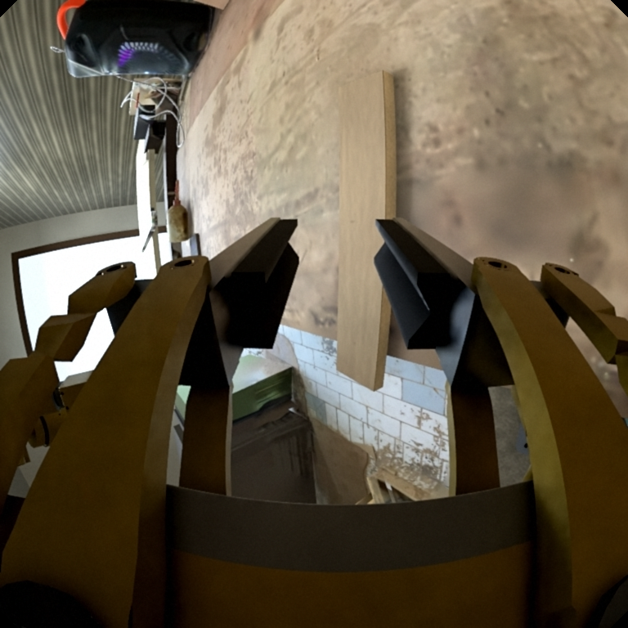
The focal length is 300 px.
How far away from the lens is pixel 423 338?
0.069 meters

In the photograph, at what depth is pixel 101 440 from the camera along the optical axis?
1.7cm

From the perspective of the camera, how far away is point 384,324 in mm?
259

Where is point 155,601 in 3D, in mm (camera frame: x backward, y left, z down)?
(-9, 8, 15)

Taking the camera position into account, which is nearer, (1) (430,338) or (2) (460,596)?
(2) (460,596)

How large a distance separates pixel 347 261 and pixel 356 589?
0.888 ft

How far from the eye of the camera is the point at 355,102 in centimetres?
21.8

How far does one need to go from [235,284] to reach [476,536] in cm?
6.2

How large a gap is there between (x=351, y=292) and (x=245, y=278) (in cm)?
22.0

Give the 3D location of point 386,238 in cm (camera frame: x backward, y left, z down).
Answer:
(-9.7, -2.5, -2.6)

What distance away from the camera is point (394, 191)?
0.739ft

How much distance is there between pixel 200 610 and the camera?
0.010 metres

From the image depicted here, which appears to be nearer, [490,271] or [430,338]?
[490,271]

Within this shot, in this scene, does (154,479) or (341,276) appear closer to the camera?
(154,479)

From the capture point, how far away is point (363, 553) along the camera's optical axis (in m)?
0.014

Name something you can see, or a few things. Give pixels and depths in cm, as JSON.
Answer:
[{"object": "beige wooden strip", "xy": [370, 109], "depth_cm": 20.7}, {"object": "yellowish glue bottle", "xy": [177, 227], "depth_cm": 74.1}, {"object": "black container", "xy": [120, 51], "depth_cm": 40.9}]

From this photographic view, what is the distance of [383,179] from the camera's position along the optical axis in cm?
21.8
